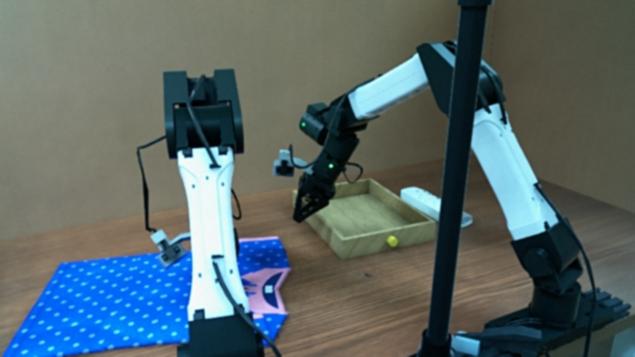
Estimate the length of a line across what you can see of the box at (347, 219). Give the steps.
Real size ≈ 23.0 cm
Edges: (312, 227), (412, 205)
Apparent size = √((412 − 312)² + (227 − 205)²) = 102 px
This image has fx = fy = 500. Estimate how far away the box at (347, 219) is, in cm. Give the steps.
Distance = focal length × real size ÷ apparent size = 500 × 23.0 ÷ 102 = 112.7 cm
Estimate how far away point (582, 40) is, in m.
1.228
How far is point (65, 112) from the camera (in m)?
1.063
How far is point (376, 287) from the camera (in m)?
0.892
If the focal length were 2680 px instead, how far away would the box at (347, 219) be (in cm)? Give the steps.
Distance = focal length × real size ÷ apparent size = 2680 × 23.0 ÷ 102 = 604.3 cm
